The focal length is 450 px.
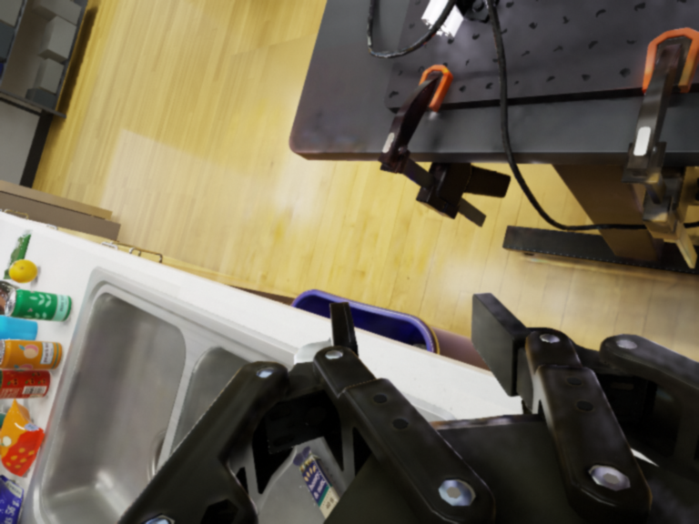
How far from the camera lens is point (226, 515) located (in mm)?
77

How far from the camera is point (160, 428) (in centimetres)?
87.4

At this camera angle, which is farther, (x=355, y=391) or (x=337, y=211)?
(x=337, y=211)

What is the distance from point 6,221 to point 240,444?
66.48 inches

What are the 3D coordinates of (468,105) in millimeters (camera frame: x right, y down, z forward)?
(107, -141, 402)

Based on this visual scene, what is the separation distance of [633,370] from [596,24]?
0.327m

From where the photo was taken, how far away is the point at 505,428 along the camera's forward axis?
0.095m

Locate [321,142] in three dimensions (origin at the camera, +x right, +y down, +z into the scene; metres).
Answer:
(-0.032, -0.140, 0.520)

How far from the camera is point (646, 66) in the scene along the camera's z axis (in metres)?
0.301

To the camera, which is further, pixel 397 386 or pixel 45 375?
pixel 45 375

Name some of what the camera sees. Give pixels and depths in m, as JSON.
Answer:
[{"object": "orange red chip bag", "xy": [23, 432], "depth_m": 0.910}, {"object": "orange soda can", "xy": [24, 357], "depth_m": 0.858}, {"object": "green can", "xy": [40, 310], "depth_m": 0.886}, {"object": "yellow fruit", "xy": [20, 267], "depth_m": 1.078}, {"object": "candy bar", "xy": [319, 477], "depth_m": 0.588}]

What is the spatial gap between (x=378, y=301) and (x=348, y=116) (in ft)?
3.436

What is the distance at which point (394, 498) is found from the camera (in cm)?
7.8

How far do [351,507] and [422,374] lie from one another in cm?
34.1

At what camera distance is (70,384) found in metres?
0.878

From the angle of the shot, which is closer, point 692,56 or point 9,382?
point 692,56

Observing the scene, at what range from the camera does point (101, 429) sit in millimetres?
929

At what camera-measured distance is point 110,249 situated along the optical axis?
881 mm
